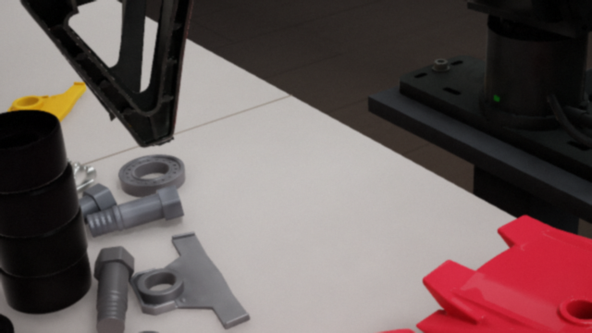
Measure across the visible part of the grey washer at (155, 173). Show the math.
Real span ~ 4.1 cm
Edges: (120, 182), (184, 166)
Span in the image = sqrt((184 - 120)**2 + (182 - 166)**2) = 66 px
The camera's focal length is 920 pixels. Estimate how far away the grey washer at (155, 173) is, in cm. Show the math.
Depth = focal length * real span / span in the image = 920 * 4.1 / 66 = 57.2 cm
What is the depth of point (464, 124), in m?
0.616
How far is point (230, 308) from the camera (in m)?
0.456
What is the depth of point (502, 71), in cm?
57.6
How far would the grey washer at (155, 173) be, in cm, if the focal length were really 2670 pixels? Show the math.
Depth = focal length * real span / span in the image = 2670 * 4.1 / 66 = 165.9 cm
